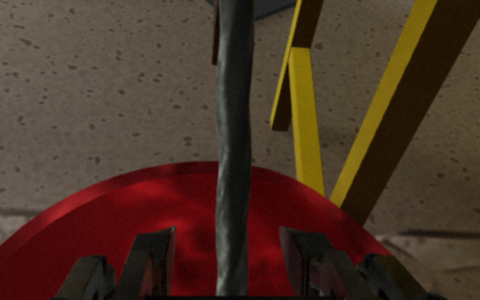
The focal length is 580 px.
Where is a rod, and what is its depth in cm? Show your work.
Pixel: (232, 64)
Edge pixels: (218, 147), (251, 148)
Size in pixels = √((251 − 218)² + (148 − 147)²) = 33 px
Real size ≈ 1.3 cm
Distance = focal length × real size / size in pixels = 580 × 1.3 / 33 = 22.8 cm
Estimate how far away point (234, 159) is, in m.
0.225
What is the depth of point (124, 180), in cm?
41.3
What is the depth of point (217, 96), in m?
0.223
